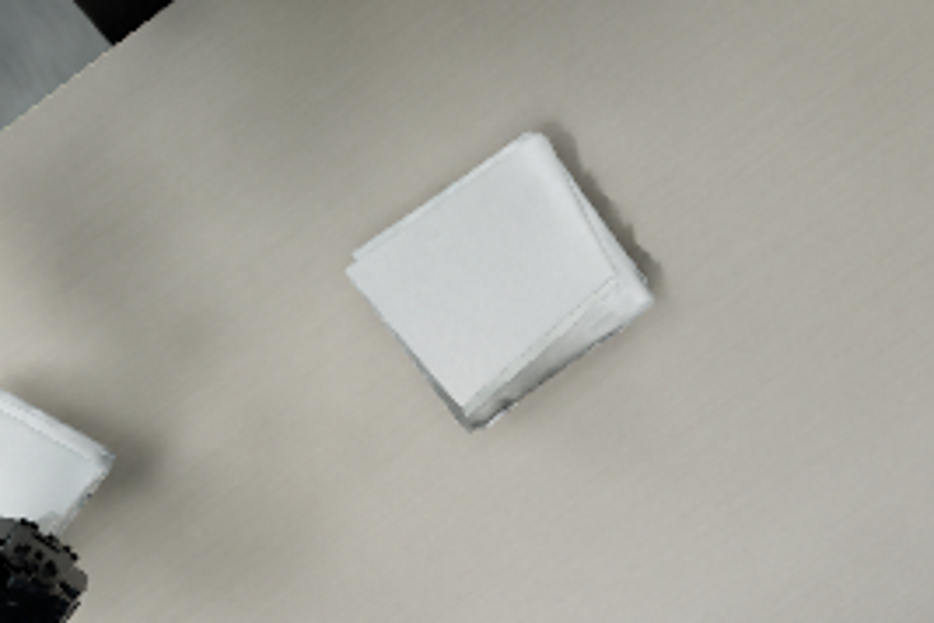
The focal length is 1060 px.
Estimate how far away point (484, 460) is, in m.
0.848
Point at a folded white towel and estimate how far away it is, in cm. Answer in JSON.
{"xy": [508, 320], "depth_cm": 80.4}
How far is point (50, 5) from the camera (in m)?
1.815
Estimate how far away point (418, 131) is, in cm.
89.5
